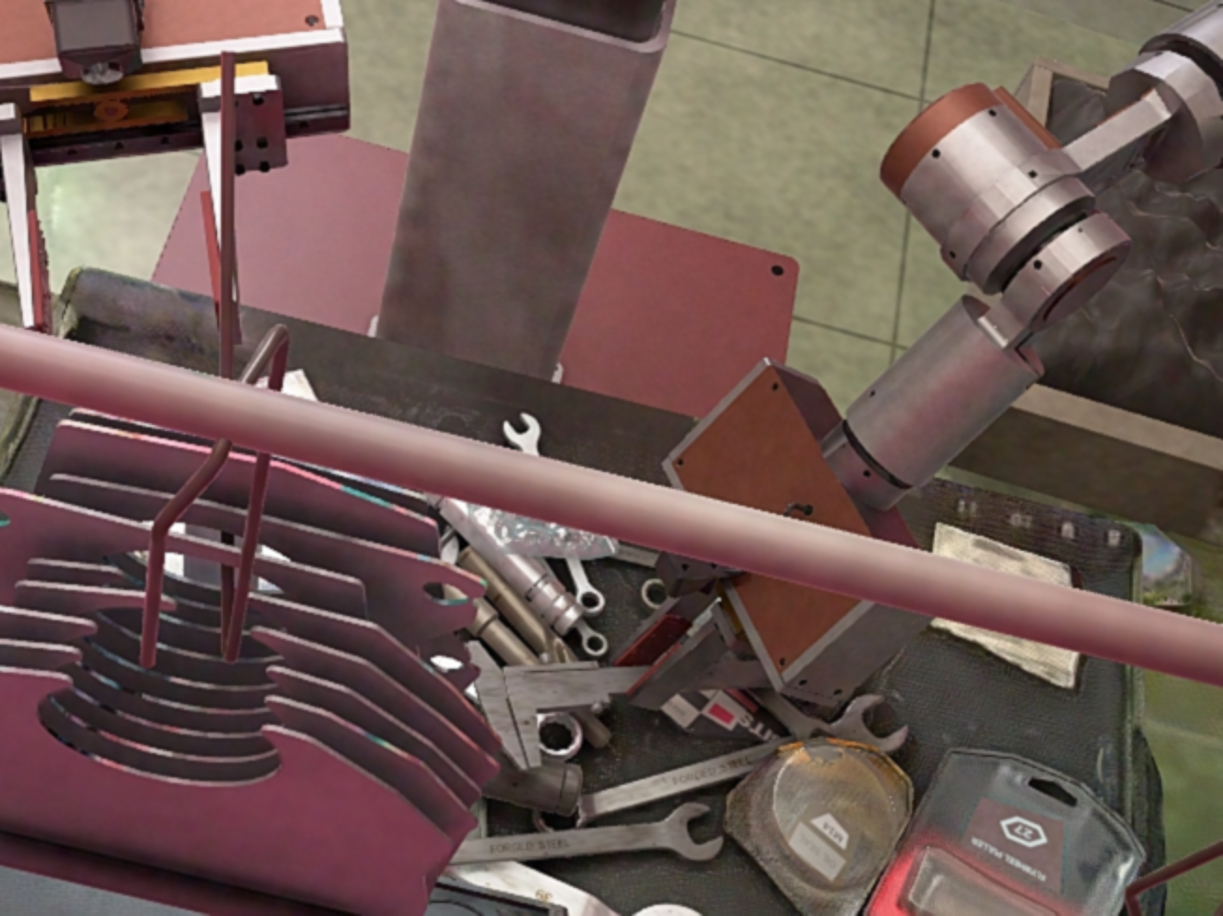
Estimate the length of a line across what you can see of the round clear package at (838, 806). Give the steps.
Physical size ≈ 9.5 cm
Opposite edges: (768, 878), (889, 756)
Size in the image = √((889 - 768)² + (878 - 756)²) = 172 px
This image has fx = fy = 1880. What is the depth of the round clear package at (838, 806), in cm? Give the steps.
Depth = focal length × physical size / size in the image = 1880 × 9.5 / 172 = 103.8 cm
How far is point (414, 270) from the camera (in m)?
1.364
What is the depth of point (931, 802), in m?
1.015
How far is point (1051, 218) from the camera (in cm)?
84.1
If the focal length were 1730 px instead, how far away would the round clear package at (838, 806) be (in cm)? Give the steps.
Depth = focal length × physical size / size in the image = 1730 × 9.5 / 172 = 95.6 cm
